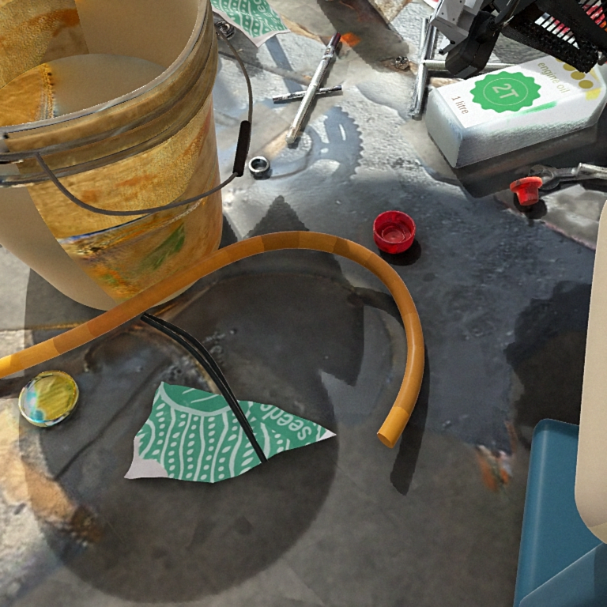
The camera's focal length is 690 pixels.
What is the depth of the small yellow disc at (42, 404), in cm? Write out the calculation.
Actual size: about 5.2 cm
Opposite edges: (27, 420), (70, 377)
Size in pixels = sqrt((70 - 27)^2 + (420 - 377)^2) = 61 px
Depth = focal length * actual size / size in pixels = 690 * 5.2 / 61 = 58.8 cm
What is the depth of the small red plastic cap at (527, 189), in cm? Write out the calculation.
Actual size: about 3.0 cm
Opposite edges: (524, 177), (531, 204)
Size in pixels = sqrt((531 - 524)^2 + (204 - 177)^2) = 28 px
Depth = focal length * actual size / size in pixels = 690 * 3.0 / 28 = 73.9 cm
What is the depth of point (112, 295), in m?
0.630
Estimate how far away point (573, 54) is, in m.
0.558
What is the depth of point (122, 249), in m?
0.565
